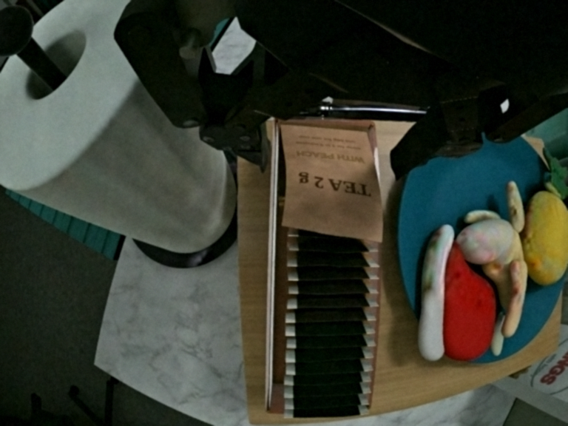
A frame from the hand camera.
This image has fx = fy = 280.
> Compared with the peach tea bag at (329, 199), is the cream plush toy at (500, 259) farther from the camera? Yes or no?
yes
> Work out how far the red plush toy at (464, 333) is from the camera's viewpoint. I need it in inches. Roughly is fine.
7 in
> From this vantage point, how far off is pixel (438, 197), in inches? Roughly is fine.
10 in
